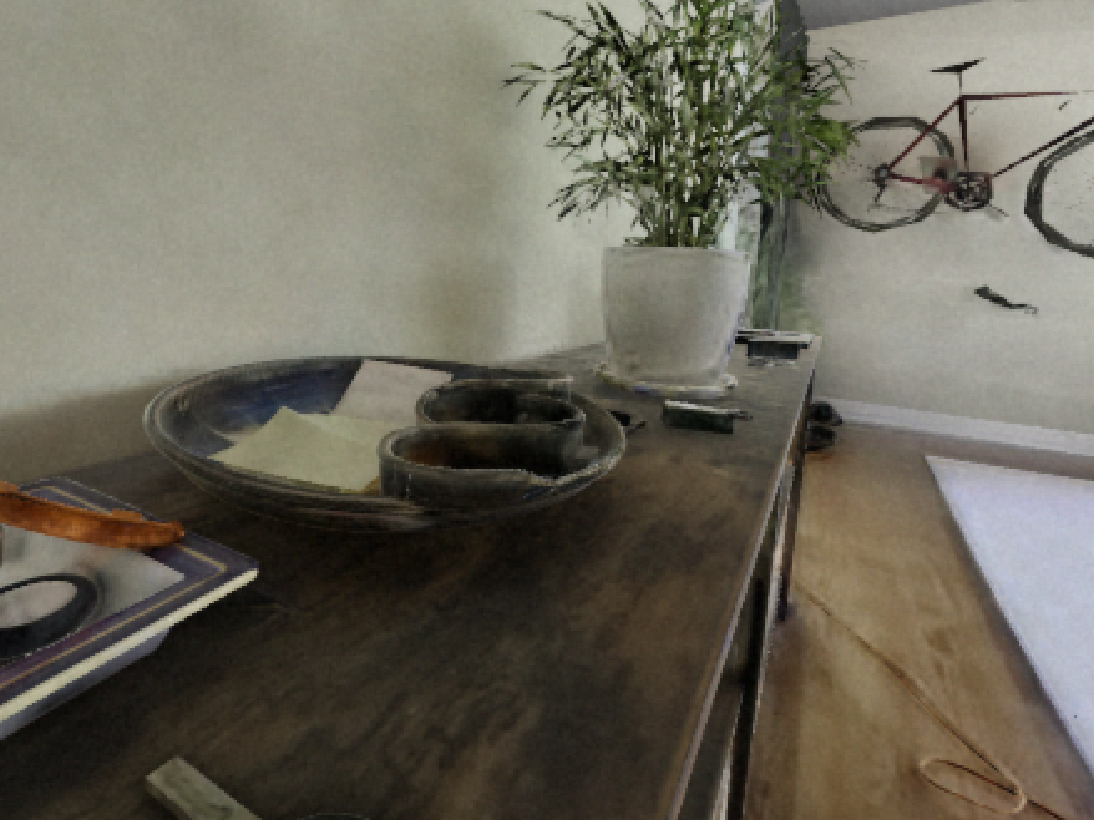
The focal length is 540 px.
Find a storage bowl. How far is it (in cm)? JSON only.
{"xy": [499, 464], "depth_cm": 27.7}
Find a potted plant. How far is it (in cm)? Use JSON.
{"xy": [646, 290], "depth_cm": 57.6}
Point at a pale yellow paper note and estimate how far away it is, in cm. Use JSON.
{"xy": [297, 449], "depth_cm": 31.4}
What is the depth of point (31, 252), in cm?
30.6
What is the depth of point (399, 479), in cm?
21.3
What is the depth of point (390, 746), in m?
0.15
